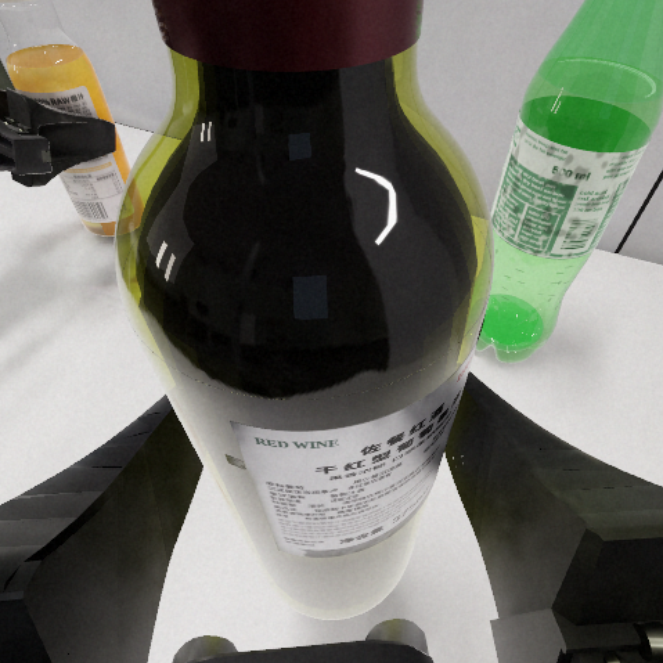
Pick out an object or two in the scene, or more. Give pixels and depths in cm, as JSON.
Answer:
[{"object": "dark wine bottle", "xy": [355, 294], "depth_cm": 5.1}, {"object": "green soda bottle", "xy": [537, 198], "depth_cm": 21.6}, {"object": "orange juice bottle", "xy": [38, 31], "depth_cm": 30.1}]

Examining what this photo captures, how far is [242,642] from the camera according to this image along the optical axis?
0.216 m

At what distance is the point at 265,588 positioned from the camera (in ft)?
0.754

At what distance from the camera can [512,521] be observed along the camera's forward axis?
0.269 feet

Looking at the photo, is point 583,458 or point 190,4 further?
point 583,458

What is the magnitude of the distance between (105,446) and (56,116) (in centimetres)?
29.9

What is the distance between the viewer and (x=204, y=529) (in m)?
0.249

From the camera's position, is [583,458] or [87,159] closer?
[583,458]

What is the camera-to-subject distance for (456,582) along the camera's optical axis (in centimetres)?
22.7

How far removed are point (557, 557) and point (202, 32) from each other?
78mm

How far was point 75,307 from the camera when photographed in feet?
1.175

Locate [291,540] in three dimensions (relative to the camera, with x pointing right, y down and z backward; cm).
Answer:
(-0.8, 4.4, -9.9)

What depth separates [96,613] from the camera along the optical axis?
67mm

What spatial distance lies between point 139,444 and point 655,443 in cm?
30.2

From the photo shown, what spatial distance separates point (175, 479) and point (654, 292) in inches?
15.62

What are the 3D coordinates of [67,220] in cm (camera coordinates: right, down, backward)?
(-23.6, -10.0, -43.1)

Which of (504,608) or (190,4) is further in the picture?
(504,608)

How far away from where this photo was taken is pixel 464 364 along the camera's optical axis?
0.071 meters
